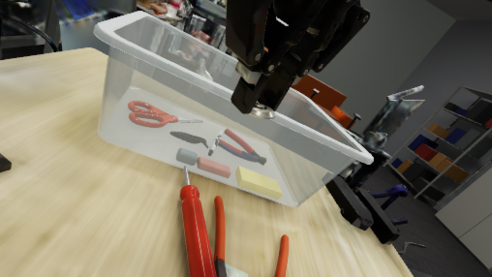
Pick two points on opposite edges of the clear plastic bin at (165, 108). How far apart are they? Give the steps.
Physical span: about 33.3 cm
Edge pixels: (106, 67), (332, 180)
Span in the image = sqrt((332 - 106)^2 + (180 - 67)^2) = 253 px
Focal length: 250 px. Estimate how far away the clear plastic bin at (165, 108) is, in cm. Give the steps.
Distance = focal length * physical span / span in the image = 250 * 33.3 / 253 = 32.9 cm
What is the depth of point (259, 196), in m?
0.405
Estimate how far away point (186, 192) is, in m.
0.297
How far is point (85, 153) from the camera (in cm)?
30.1
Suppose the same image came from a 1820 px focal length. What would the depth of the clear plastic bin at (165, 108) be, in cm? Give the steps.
Distance = focal length * physical span / span in the image = 1820 * 33.3 / 253 = 239.5 cm
